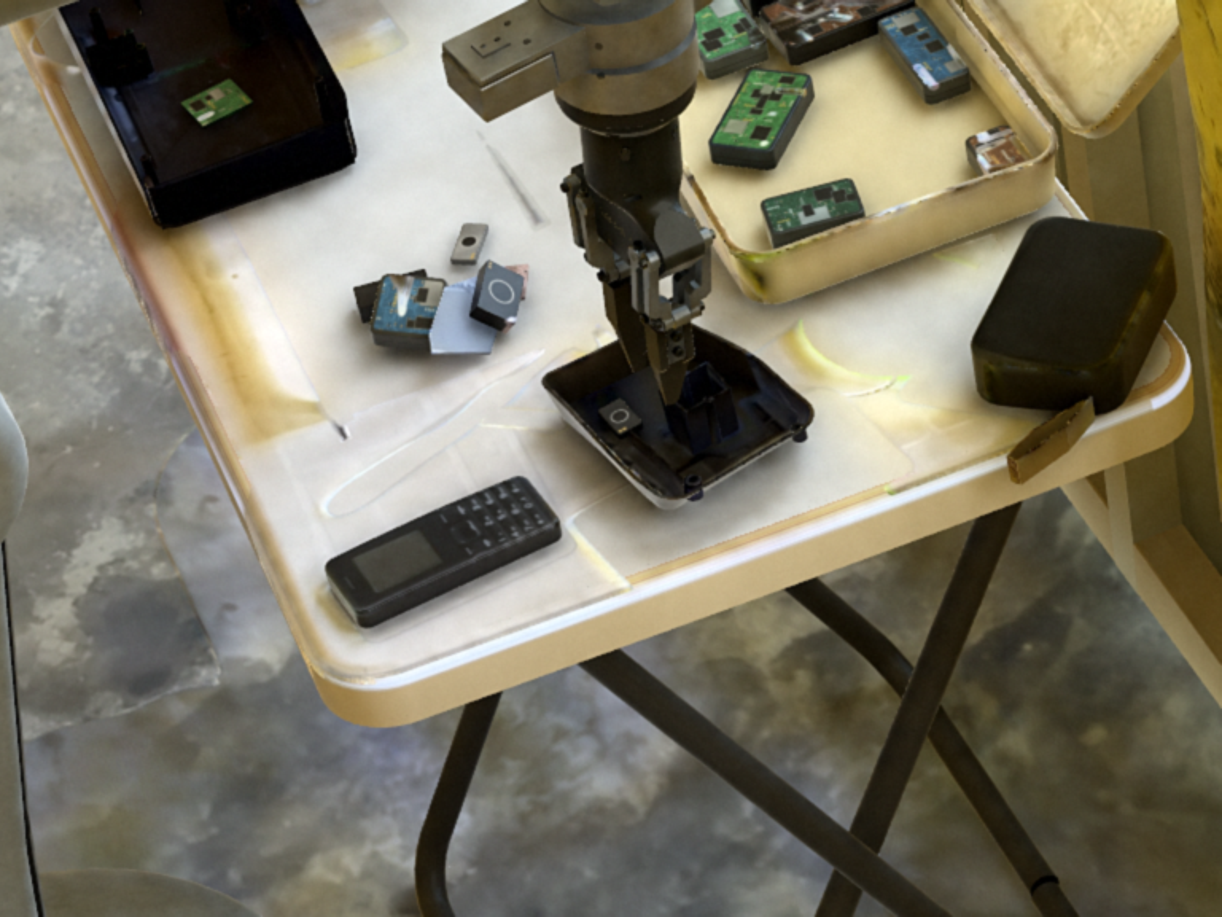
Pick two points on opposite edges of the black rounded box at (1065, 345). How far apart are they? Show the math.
Actual span ≈ 8.7 cm
Edges: (988, 307), (1135, 381)
Apparent span = √((1135 − 988)² + (381 − 307)²) = 165 px
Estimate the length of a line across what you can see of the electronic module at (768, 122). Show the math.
Actual span ≈ 4.3 cm
Edges: (730, 102), (793, 136)
Apparent span = √((793 − 730)² + (136 − 102)²) = 72 px
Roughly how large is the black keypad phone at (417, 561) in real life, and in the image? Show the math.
Actual span ≈ 12.1 cm
Edges: (339, 598), (545, 502)
Apparent span = √((545 − 339)² + (598 − 502)²) = 227 px
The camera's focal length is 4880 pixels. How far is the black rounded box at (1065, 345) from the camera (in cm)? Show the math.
Distance = focal length × actual span / apparent span = 4880 × 8.7 / 165 = 257.3 cm
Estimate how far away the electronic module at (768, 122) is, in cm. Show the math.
Distance = focal length × actual span / apparent span = 4880 × 4.3 / 72 = 291.4 cm
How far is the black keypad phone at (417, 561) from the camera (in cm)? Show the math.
Distance = focal length × actual span / apparent span = 4880 × 12.1 / 227 = 260.1 cm
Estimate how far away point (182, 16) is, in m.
2.970
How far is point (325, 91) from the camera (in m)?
2.815
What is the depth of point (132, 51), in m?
2.943
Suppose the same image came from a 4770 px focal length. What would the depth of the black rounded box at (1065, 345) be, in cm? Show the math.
Distance = focal length × actual span / apparent span = 4770 × 8.7 / 165 = 251.5 cm
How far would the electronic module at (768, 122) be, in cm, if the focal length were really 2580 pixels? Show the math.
Distance = focal length × actual span / apparent span = 2580 × 4.3 / 72 = 154.1 cm
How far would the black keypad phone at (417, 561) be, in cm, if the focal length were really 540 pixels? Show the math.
Distance = focal length × actual span / apparent span = 540 × 12.1 / 227 = 28.8 cm
